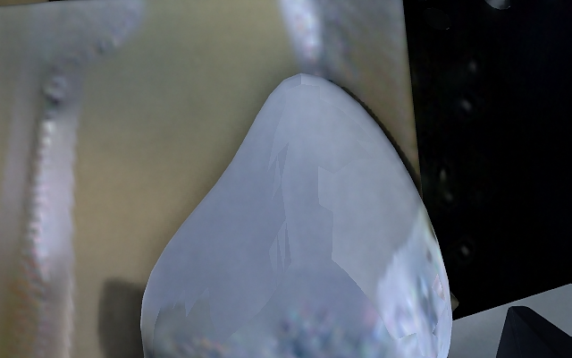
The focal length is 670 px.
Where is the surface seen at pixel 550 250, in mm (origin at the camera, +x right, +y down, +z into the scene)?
(185, 50, 469)

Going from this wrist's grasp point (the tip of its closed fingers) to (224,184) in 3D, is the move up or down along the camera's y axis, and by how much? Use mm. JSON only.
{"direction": "up", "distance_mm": 26}

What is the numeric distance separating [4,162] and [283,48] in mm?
64

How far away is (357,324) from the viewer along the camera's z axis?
10.8cm

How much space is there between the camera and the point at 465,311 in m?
0.477

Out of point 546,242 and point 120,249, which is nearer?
point 120,249

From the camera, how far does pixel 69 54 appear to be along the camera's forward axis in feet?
0.449

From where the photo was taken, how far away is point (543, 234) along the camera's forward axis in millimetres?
467

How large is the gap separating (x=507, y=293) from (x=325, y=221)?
1.302 ft

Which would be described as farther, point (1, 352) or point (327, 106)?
point (1, 352)

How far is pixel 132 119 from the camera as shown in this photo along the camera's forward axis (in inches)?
5.49

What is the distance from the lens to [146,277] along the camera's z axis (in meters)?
0.146

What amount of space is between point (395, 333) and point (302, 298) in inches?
0.65

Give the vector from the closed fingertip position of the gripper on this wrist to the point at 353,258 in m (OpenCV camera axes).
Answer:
(0.018, -0.014, -0.001)

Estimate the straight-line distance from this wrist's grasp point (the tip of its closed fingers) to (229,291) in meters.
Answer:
0.009

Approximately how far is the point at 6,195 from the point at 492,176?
1.229ft

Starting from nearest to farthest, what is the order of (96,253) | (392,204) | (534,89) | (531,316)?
(531,316) < (392,204) < (96,253) < (534,89)

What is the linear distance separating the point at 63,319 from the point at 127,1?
0.231 ft

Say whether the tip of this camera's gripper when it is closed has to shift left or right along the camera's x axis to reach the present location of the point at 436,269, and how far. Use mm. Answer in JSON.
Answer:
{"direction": "right", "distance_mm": 35}

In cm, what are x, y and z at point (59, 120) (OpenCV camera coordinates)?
(-4.7, -1.2, 13.9)

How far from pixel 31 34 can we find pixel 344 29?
64mm

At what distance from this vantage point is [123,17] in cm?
13.5

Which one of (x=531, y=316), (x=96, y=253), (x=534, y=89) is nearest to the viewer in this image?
(x=531, y=316)

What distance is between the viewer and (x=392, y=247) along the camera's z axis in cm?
11.9

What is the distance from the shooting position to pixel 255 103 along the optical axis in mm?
139

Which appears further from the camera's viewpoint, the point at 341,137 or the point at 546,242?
the point at 546,242

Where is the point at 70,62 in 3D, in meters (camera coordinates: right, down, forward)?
(-0.044, -0.024, 0.137)
